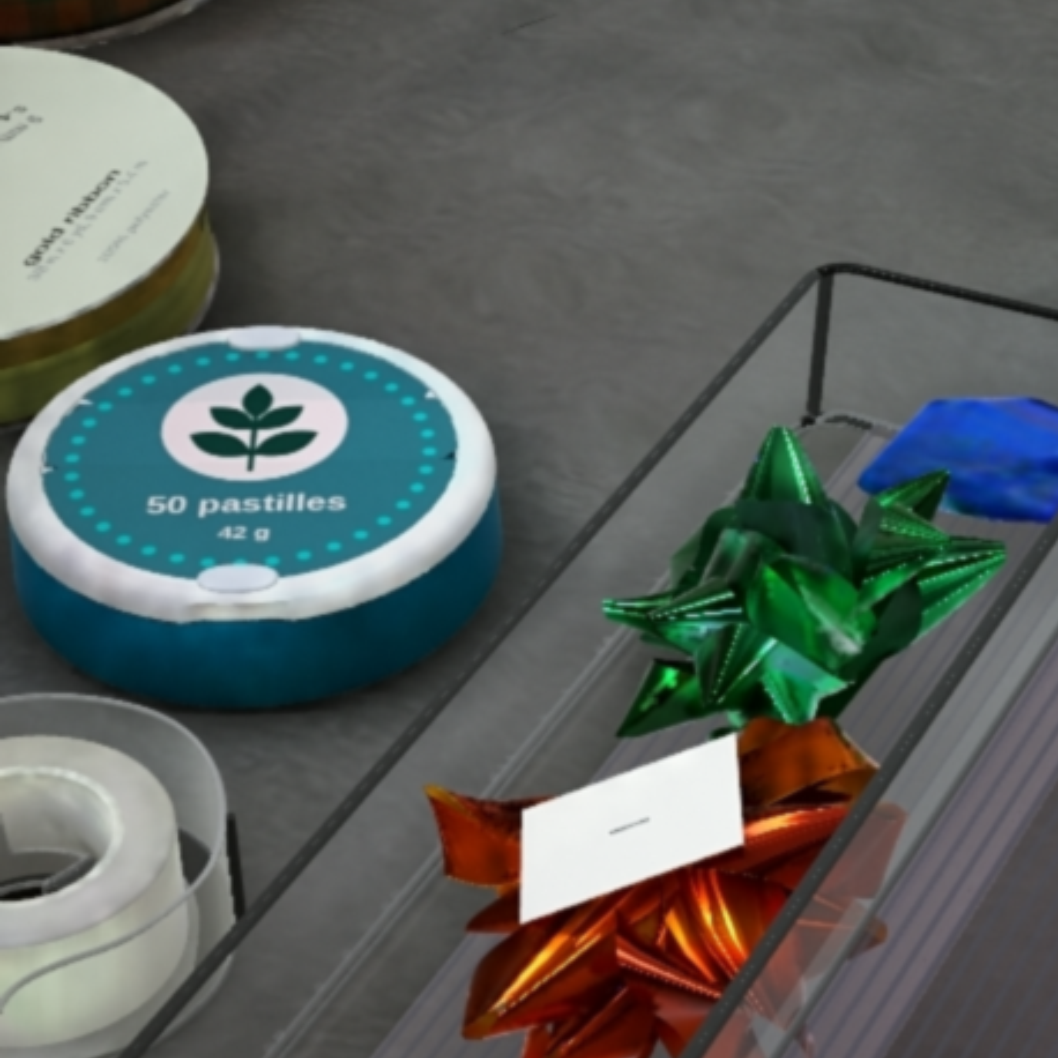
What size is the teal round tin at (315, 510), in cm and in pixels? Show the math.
Actual size ≈ 7.6 cm
Endpoints: (11, 539), (498, 494)
Apparent size = √((498 - 11)² + (539 - 494)²) = 489 px
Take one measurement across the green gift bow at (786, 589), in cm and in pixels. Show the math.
Actual size ≈ 5.7 cm
Endpoints: (627, 736), (905, 480)
Apparent size = √((905 - 627)² + (736 - 480)²) = 378 px
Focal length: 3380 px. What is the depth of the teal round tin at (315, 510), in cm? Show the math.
Distance from the camera = focal length · actual size / apparent size = 3380 · 7.6 / 489 = 52.5 cm
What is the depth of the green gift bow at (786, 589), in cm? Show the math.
Distance from the camera = focal length · actual size / apparent size = 3380 · 5.7 / 378 = 51.0 cm
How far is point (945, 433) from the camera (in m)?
0.565
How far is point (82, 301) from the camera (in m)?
0.581
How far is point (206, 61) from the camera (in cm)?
68.7
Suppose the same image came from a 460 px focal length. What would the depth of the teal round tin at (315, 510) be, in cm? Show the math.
Distance from the camera = focal length · actual size / apparent size = 460 · 7.6 / 489 = 7.1 cm
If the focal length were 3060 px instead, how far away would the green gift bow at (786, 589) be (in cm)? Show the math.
Distance from the camera = focal length · actual size / apparent size = 3060 · 5.7 / 378 = 46.1 cm
